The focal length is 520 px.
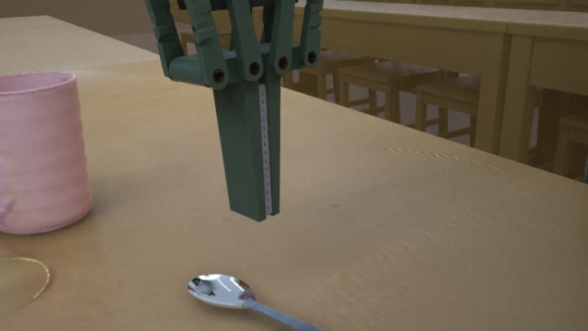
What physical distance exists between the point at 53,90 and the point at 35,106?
0.02 m

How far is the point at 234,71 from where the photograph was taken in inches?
9.00

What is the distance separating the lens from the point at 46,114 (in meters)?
0.35

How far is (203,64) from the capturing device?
0.695ft

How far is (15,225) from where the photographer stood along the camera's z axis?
375mm

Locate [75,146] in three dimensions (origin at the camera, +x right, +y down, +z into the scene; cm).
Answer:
(-16.0, -1.4, 38.3)

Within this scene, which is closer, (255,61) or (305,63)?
(255,61)

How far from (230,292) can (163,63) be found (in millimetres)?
136

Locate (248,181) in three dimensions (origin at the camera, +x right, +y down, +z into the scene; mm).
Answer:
(-22, 8, 257)

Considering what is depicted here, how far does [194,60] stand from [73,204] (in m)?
0.22

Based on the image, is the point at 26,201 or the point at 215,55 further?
the point at 26,201

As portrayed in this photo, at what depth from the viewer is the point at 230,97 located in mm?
243

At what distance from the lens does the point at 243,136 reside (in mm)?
247

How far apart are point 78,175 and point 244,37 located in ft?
0.75

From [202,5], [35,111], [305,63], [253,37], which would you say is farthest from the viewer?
[35,111]

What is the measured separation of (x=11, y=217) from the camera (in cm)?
37.3

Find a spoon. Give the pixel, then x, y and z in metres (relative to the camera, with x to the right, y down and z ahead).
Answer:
[200,286], at (-0.053, 0.069, 0.299)

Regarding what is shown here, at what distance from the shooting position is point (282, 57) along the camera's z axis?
0.24 meters
